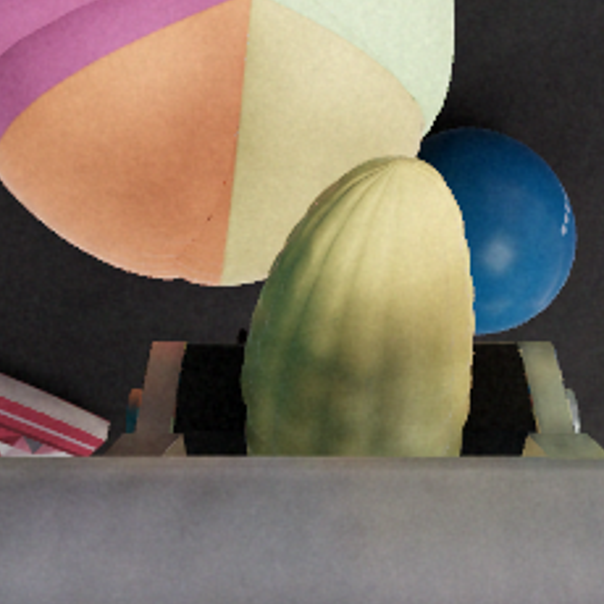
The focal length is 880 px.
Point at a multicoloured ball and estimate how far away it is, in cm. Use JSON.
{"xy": [290, 51], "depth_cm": 15.1}
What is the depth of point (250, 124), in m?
0.154
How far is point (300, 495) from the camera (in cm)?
6.9
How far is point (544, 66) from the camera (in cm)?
26.6
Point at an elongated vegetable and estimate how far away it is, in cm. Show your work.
Position in the image: (389, 374)
Edge pixels: (257, 305), (472, 305)
Apparent size = 472 - 257 = 215 px
Real size ~ 2.6 cm
Depth = focal length * real size / apparent size = 880 * 2.6 / 215 = 10.6 cm
